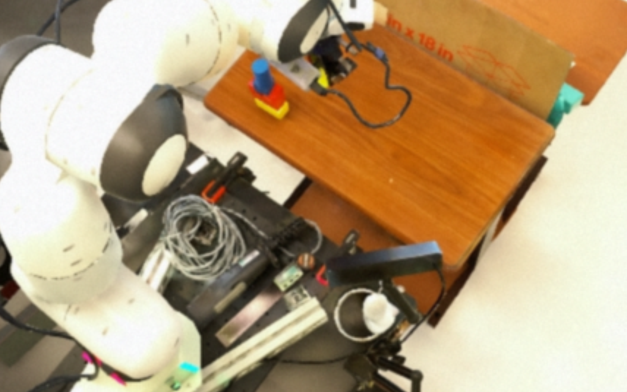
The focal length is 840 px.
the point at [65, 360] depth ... 146 cm
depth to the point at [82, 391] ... 137 cm
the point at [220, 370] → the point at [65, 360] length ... 28 cm
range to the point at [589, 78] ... 176 cm
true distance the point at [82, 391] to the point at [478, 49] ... 94 cm
